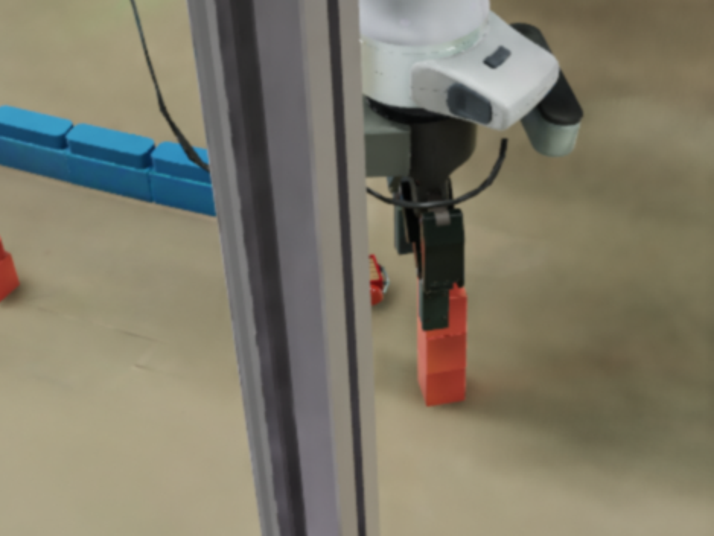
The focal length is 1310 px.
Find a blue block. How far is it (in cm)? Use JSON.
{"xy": [125, 163], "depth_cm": 127.7}
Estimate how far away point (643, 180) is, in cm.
123.8
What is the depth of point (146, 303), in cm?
118.9
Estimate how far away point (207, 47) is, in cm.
38.4
